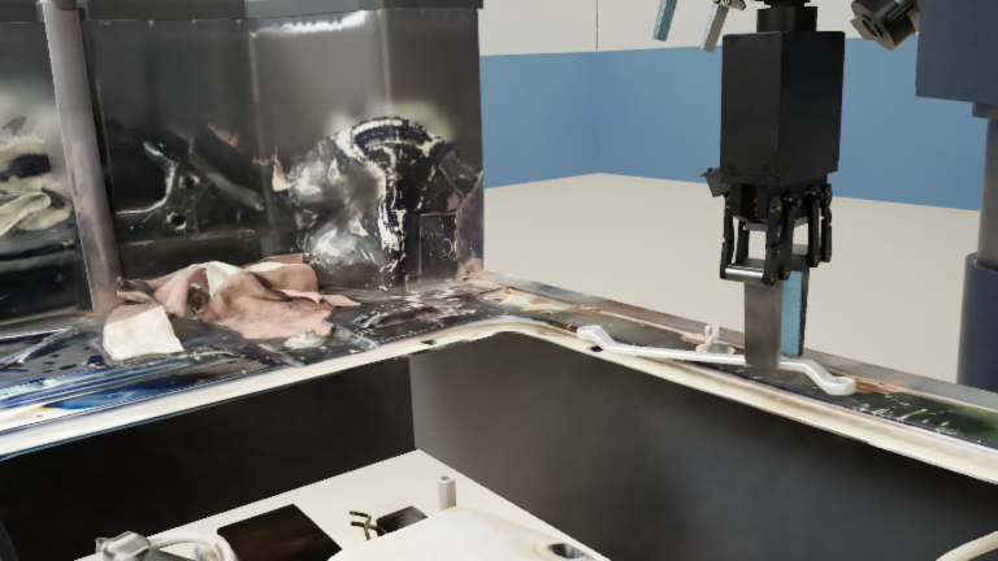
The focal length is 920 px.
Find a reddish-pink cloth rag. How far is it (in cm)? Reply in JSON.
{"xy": [257, 312], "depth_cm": 87.5}
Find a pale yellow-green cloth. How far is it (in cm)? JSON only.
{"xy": [40, 208], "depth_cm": 86.9}
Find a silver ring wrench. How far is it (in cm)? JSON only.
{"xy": [597, 334], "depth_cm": 73.7}
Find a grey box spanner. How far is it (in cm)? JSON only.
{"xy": [448, 501], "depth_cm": 60.8}
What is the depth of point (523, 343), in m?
0.988
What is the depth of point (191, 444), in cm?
104.1
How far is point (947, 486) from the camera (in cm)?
62.0
